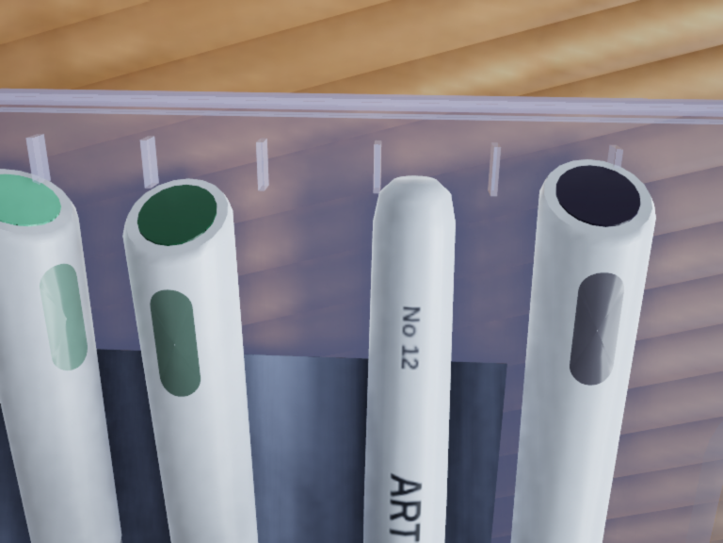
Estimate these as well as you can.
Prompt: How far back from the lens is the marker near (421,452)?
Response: 8.8 cm.

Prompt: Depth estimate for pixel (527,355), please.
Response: 8.7 cm.

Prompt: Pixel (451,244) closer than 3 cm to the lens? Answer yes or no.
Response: No.

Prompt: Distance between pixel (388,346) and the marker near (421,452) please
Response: 1.5 cm.

